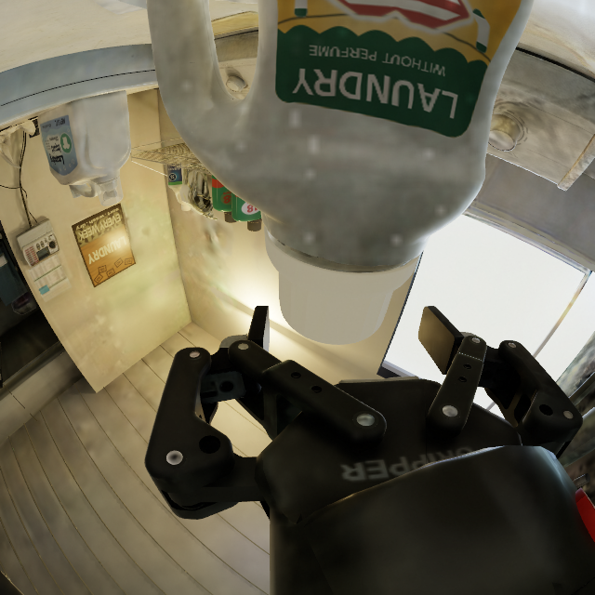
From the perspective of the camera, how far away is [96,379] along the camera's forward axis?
5.103 ft

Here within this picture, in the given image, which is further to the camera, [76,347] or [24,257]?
[76,347]

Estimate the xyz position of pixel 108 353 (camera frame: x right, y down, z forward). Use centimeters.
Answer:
(-118.6, 35.2, 158.2)

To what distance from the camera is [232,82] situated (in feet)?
1.557

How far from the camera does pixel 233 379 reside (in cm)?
10.9

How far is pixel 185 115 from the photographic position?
0.308 ft

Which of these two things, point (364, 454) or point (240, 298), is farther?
point (240, 298)

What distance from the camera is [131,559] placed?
87.0cm

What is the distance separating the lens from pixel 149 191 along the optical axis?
1.394 m

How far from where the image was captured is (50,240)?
1.005m

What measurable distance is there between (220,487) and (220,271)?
5.106ft

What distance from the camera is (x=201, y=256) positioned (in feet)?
5.244

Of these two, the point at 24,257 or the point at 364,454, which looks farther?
the point at 24,257

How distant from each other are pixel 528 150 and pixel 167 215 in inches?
66.75

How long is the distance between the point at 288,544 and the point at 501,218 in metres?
0.853

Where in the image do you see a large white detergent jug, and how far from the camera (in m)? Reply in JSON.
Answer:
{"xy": [75, 126], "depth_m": 0.405}

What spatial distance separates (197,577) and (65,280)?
5.153ft

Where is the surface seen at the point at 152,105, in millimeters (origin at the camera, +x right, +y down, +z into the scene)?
(-726, -957, 1144)
